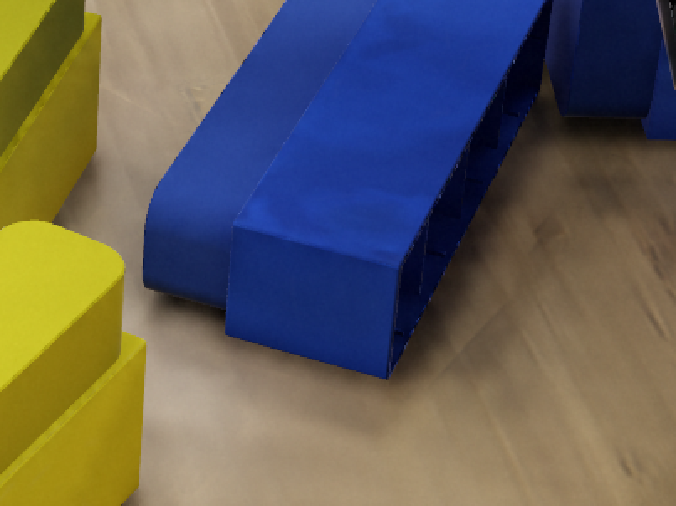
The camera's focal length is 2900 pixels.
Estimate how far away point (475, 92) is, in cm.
66.6
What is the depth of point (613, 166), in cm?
70.0
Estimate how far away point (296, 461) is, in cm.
60.3
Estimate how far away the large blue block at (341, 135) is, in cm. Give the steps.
Real span ≈ 6.7 cm
Endpoints: (231, 77), (479, 207)
Span in pixels = √((479 - 231)² + (207 - 77)²) = 280 px
Distance = focal length × real span / span in pixels = 2900 × 6.7 / 280 = 69.4 cm
